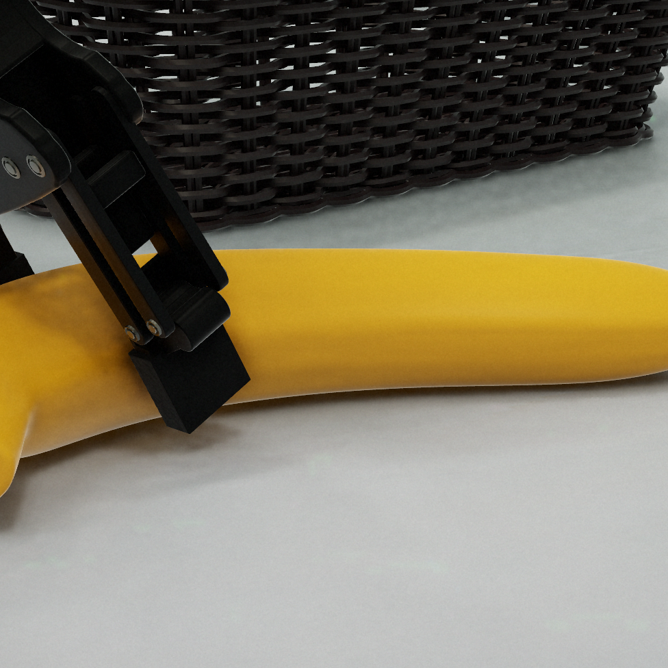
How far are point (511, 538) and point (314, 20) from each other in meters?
0.493

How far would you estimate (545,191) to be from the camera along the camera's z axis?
800mm

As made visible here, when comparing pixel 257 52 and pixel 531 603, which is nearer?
pixel 531 603

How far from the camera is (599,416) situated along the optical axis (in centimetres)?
55.7

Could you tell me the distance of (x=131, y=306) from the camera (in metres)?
0.515

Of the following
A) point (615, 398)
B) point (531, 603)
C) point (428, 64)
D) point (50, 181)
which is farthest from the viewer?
point (428, 64)

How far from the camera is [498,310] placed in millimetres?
566

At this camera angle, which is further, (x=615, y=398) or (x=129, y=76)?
(x=129, y=76)

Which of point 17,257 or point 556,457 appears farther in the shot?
point 17,257

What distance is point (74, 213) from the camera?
0.507 meters

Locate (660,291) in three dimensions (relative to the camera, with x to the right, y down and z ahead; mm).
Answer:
(72, -9, 575)

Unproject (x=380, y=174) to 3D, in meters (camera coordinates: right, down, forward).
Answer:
(0.014, -0.048, 0.794)

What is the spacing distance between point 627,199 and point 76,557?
34.8 cm

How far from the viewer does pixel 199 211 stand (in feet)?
2.453

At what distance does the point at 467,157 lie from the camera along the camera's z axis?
819 mm

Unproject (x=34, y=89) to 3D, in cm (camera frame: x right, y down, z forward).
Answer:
(-5.8, -4.8, 51.1)

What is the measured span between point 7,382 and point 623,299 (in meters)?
0.143

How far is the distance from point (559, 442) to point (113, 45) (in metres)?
0.234

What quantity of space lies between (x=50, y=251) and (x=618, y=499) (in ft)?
0.880

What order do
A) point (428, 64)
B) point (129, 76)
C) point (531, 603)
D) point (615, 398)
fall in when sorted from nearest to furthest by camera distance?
point (531, 603) → point (615, 398) → point (129, 76) → point (428, 64)

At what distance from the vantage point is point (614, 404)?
1.859ft

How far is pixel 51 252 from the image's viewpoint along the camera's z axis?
2.385 ft

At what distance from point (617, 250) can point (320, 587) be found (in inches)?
11.03
